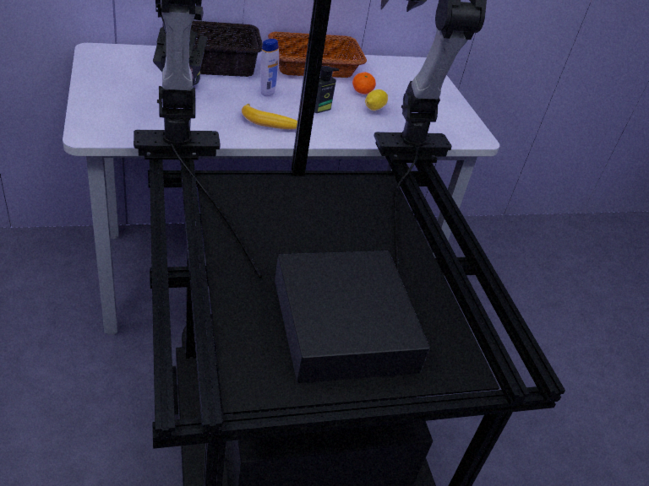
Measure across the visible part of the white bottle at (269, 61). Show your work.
Actual size ≈ 16.5 cm
Edge pixels: (268, 96), (271, 38)
Size in the image = sqrt((271 - 268)^2 + (96 - 38)^2) = 58 px
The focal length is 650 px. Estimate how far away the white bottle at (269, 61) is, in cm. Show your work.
Depth = focal length * actual size / size in the image = 650 * 16.5 / 58 = 184.9 cm
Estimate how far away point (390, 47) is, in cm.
226.7
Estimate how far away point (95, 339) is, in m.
2.07
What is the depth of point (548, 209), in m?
2.98
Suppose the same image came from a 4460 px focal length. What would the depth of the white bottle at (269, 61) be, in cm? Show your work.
Depth = focal length * actual size / size in the image = 4460 * 16.5 / 58 = 1268.8 cm
